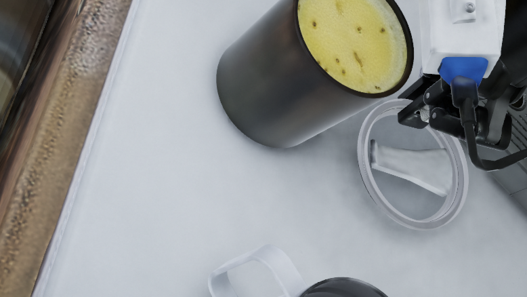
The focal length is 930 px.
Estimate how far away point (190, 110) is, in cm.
59.5
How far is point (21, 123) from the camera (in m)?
0.627
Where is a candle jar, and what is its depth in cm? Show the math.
Position in the image: (357, 33)
Edge pixels: (220, 102), (399, 7)
Size in pixels = √((399 − 220)² + (102 − 7)²) = 203 px
True size ≈ 12.9 cm
Distance from the camera = focal length × true size / size in pixels = 930 × 12.9 / 203 = 59.1 cm
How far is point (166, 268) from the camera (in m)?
0.544
